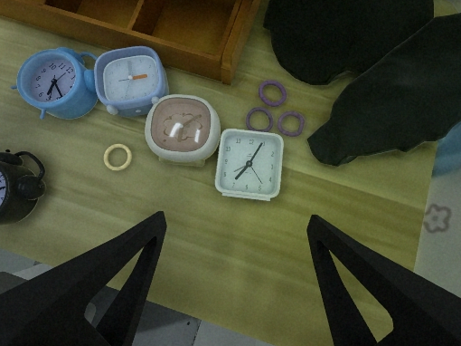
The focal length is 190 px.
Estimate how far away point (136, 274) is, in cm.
9.5
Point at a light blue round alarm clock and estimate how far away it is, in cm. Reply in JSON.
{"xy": [56, 69], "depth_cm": 25.3}
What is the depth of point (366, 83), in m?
0.25
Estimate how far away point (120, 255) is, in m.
0.07
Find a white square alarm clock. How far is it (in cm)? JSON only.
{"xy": [243, 158], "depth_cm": 24.2}
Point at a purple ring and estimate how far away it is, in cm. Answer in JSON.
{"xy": [251, 111], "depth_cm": 28.1}
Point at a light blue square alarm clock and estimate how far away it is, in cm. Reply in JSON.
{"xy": [135, 66], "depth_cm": 25.9}
